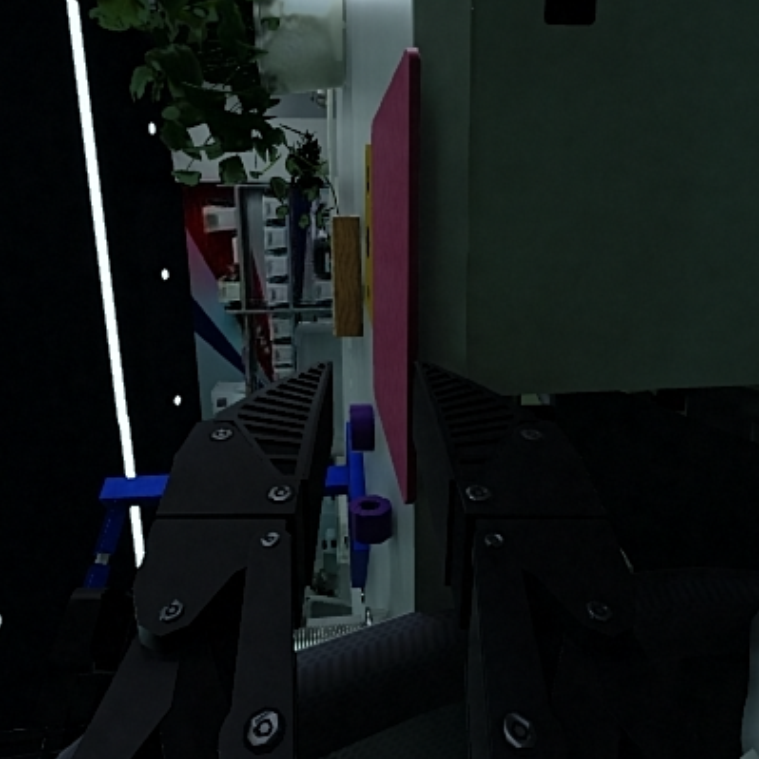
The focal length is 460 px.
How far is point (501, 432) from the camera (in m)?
0.108
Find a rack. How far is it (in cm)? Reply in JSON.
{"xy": [352, 303], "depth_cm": 49.3}
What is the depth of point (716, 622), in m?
0.233
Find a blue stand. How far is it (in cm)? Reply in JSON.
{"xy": [130, 493], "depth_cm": 56.1}
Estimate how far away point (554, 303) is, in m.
0.217
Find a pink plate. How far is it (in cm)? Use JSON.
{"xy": [408, 139], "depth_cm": 15.6}
